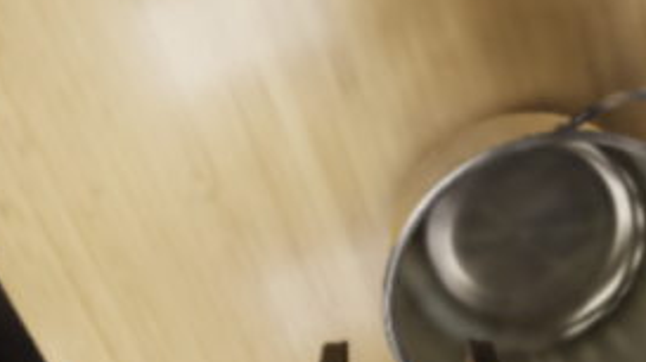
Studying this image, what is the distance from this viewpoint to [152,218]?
244mm

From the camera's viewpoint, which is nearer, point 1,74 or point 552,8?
point 552,8

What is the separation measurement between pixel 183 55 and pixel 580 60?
0.16m

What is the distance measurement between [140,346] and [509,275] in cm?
17.3

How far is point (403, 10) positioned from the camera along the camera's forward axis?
20.5cm

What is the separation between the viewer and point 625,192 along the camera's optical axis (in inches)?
8.54

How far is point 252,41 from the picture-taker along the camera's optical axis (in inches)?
8.45

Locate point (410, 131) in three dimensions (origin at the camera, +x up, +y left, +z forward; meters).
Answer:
(0.021, -0.037, 0.221)

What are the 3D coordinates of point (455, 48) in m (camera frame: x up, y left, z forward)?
(0.054, -0.054, 0.208)

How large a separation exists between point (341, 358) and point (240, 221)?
0.11 meters

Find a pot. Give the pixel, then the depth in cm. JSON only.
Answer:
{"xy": [630, 251], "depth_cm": 22.5}

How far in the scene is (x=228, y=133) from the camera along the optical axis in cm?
22.8

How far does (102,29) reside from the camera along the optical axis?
0.718 ft

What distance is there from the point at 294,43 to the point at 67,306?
159 millimetres

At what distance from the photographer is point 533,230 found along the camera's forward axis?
0.751 feet

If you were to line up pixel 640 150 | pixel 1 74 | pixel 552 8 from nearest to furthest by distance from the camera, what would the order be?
1. pixel 640 150
2. pixel 552 8
3. pixel 1 74

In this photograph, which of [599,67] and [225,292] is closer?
[599,67]

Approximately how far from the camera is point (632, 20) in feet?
0.65
